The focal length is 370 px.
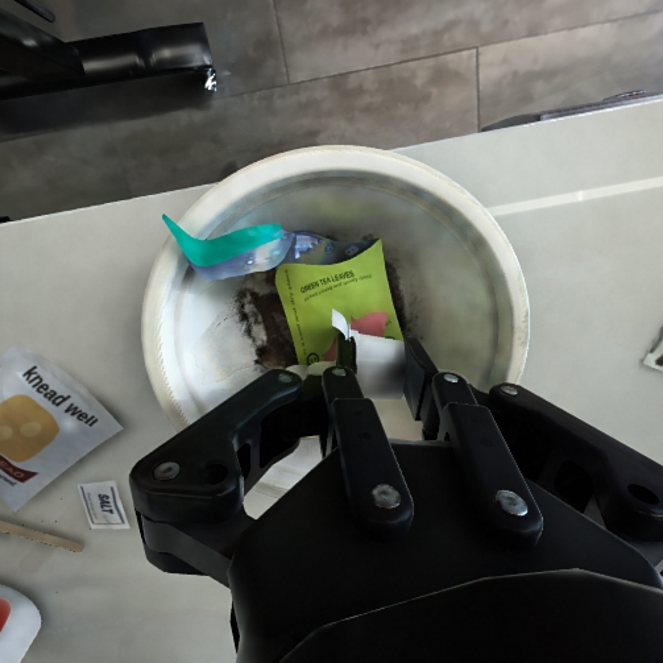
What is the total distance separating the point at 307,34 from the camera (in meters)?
0.853

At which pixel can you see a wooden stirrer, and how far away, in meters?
(36, 534), 0.244 meters

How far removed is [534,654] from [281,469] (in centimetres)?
15.5

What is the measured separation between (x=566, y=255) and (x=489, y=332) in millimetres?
75

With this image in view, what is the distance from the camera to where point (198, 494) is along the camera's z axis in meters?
0.075

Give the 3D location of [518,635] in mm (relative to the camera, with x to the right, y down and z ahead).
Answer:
(17, 28, 34)

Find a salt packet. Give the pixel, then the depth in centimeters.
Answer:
(107,504), 23.9 centimeters

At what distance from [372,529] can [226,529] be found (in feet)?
0.104

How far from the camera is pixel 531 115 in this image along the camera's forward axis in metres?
0.211

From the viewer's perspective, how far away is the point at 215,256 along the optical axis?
5.07 inches

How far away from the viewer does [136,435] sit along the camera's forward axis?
0.224 metres

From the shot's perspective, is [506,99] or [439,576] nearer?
[439,576]

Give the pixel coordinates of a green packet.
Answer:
[356, 280]

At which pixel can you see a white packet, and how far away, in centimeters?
(29, 435), 21.0 centimeters

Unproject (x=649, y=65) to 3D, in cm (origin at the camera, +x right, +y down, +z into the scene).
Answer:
(77.6, -65.1, 89.3)

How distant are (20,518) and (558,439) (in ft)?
1.053

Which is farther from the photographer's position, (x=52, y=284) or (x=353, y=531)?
(x=52, y=284)

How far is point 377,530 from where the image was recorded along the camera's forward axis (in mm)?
68

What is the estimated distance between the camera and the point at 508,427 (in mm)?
120

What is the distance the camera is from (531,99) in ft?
2.997

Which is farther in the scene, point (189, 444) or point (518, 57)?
point (518, 57)
